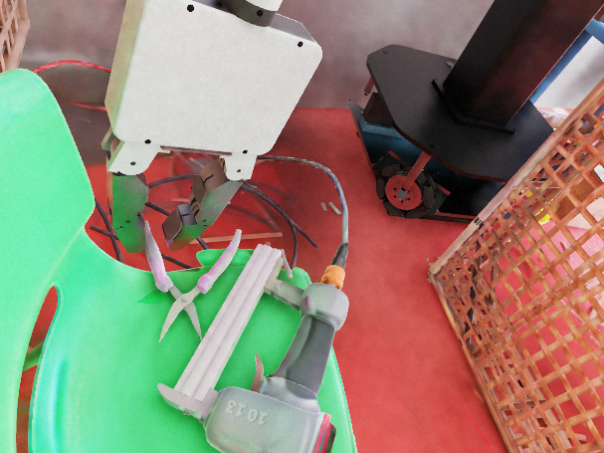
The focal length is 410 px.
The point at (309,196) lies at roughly 103.4 cm from the camera.
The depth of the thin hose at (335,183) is 58.4 cm.
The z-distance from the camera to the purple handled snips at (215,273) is 48.0 cm.
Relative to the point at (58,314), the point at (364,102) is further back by 97.8 cm.
